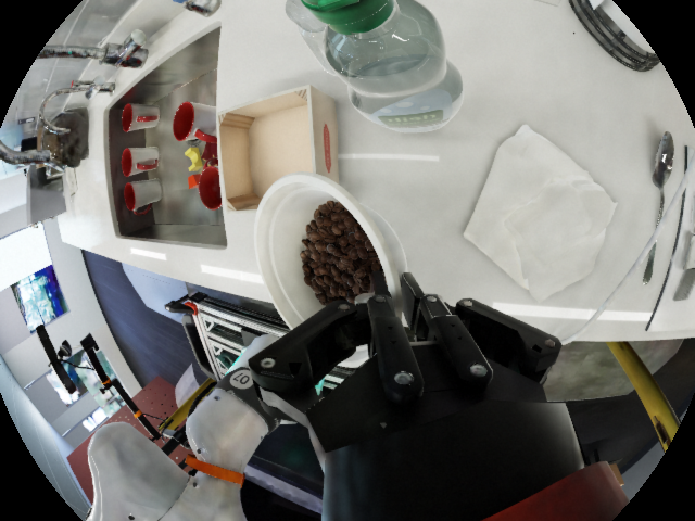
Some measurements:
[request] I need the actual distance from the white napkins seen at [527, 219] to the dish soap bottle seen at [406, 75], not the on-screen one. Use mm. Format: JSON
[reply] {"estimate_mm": 231}
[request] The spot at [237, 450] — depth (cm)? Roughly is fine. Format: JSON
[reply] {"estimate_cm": 26}
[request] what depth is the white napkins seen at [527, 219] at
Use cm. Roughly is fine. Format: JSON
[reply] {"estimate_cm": 23}
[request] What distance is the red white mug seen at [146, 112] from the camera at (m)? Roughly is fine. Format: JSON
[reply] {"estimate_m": 0.50}
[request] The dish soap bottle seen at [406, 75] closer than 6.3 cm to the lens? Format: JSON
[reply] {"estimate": false}
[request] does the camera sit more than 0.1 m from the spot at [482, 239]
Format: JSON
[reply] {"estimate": true}
